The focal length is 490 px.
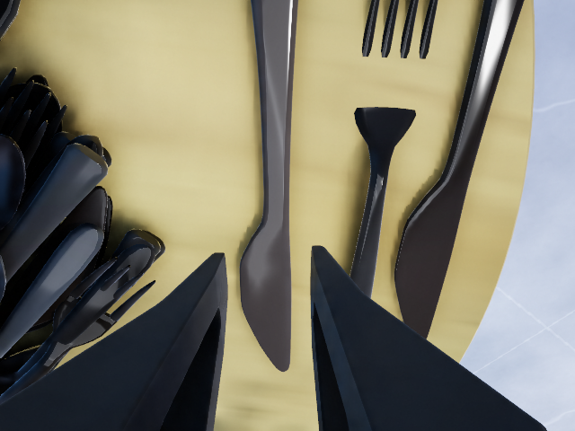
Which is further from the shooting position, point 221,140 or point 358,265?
point 358,265

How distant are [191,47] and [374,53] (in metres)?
0.055

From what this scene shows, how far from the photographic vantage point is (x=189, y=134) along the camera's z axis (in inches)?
6.38

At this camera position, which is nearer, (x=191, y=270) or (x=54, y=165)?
(x=54, y=165)

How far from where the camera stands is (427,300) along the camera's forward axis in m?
0.200

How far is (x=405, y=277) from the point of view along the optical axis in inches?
7.60

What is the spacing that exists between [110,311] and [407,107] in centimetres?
14.5

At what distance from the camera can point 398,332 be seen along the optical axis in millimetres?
74

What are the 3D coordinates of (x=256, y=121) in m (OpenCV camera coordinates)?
(-0.010, -0.031, 0.160)

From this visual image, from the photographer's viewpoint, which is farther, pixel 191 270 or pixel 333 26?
pixel 191 270

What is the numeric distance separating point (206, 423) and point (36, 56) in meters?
0.118

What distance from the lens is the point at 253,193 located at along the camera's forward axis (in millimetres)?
175

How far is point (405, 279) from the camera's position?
194 millimetres

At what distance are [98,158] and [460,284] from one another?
14.5 cm

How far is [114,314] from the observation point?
192mm

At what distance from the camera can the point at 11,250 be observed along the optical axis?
16.5cm

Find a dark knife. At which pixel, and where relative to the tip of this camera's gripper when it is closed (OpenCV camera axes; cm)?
(263,263), offset (-0.4, 0.5, 6.1)

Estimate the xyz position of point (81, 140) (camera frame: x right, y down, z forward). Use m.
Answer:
(-0.064, -0.023, 0.150)
